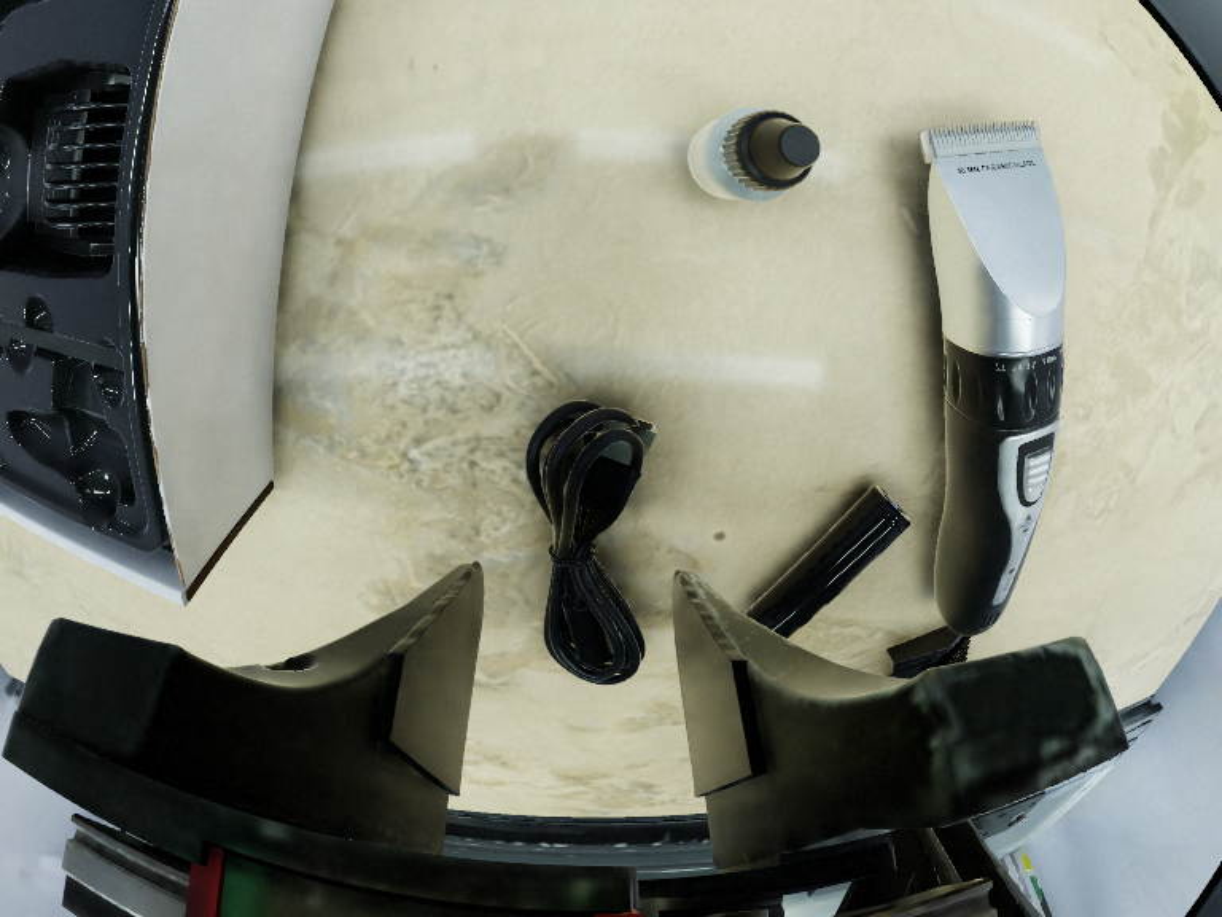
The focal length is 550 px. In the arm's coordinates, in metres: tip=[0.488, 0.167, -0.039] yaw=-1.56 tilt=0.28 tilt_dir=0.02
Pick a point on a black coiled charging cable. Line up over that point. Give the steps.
Black coiled charging cable: pixel (605, 464)
Where the gripper would land: (577, 499)
Gap right in the image ≈ 0.008 m
Gap up in the image ≈ 0.022 m
Image right, in the arm's axes = (cos(yaw), sin(yaw)) = (cos(-1.56), sin(-1.56)) = (0.011, -1.000)
Image up, in the arm's axes = (-sin(yaw), cos(yaw)) = (1.000, 0.011)
Move = gap right · image right + gap up · image up = 0.008 · (0.011, -1.000) + 0.022 · (1.000, 0.011) = (0.022, -0.008) m
New position = tip + move = (0.488, 0.167) + (0.022, -0.008) = (0.510, 0.159) m
Distance to move = √(0.022² + (-0.008)²) = 0.023 m
Lined up already (within 0.02 m)? 0.023 ≥ 0.02, so no
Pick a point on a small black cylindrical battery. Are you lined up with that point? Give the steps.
Small black cylindrical battery: pixel (879, 522)
Where the gripper would land: (577, 499)
Gap right in the image ≈ 0.095 m
Gap up in the image ≈ 0.000 m
Image right, in the arm's axes = (cos(yaw), sin(yaw)) = (cos(-1.56), sin(-1.56)) = (0.011, -1.000)
Image up, in the arm's axes = (-sin(yaw), cos(yaw)) = (1.000, 0.011)
Move = gap right · image right + gap up · image up = 0.095 · (0.011, -1.000) + 0.000 · (1.000, 0.011) = (0.001, -0.095) m
New position = tip + move = (0.488, 0.167) + (0.001, -0.095) = (0.489, 0.072) m
Distance to move = √(0.001² + (-0.095)²) = 0.095 m
Lined up (within 0.02 m)? 0.095 ≥ 0.02, so no
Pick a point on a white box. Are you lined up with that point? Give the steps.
White box: pixel (225, 460)
Where the gripper would land: (577, 499)
Gap right in the image ≈ -0.097 m
Gap up in the image ≈ 0.032 m
Image right, in the arm's axes = (cos(yaw), sin(yaw)) = (cos(-1.56), sin(-1.56)) = (0.011, -1.000)
Image up, in the arm's axes = (-sin(yaw), cos(yaw)) = (1.000, 0.011)
Move = gap right · image right + gap up · image up = -0.097 · (0.011, -1.000) + 0.032 · (1.000, 0.011) = (0.031, 0.097) m
New position = tip + move = (0.488, 0.167) + (0.031, 0.097) = (0.519, 0.264) m
Distance to move = √(0.031² + 0.097²) = 0.102 m
Lined up (within 0.02 m)? 0.102 ≥ 0.02, so no
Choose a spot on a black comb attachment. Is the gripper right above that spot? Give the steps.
Black comb attachment: pixel (56, 217)
Where the gripper would land: (577, 499)
Gap right in the image ≈ -0.131 m
Gap up in the image ≈ 0.109 m
Image right, in the arm's axes = (cos(yaw), sin(yaw)) = (cos(-1.56), sin(-1.56)) = (0.011, -1.000)
Image up, in the arm's axes = (-sin(yaw), cos(yaw)) = (1.000, 0.011)
Move = gap right · image right + gap up · image up = -0.131 · (0.011, -1.000) + 0.109 · (1.000, 0.011) = (0.108, 0.132) m
New position = tip + move = (0.488, 0.167) + (0.108, 0.132) = (0.596, 0.299) m
Distance to move = √(0.108² + 0.132²) = 0.171 m
Lined up (within 0.02 m)? 0.171 ≥ 0.02, so no
